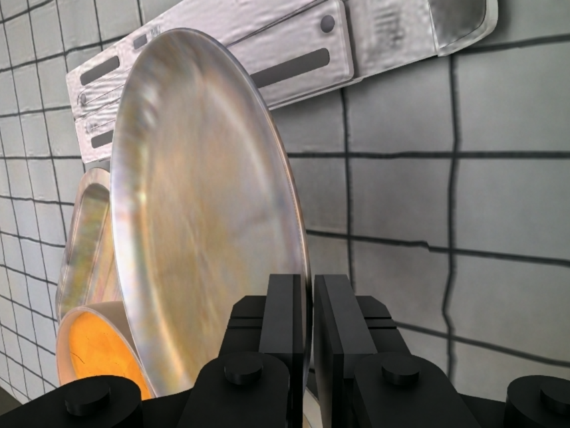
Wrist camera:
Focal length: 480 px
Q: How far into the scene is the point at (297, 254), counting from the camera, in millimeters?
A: 114 mm or so.
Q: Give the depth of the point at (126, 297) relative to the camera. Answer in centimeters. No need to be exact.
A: Approximately 21 cm.
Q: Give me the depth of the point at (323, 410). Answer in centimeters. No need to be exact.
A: Roughly 9 cm.
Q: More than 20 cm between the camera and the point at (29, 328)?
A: yes
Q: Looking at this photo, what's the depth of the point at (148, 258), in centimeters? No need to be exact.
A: Maybe 21 cm.
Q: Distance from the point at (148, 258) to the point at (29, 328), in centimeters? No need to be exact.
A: Close to 37 cm.
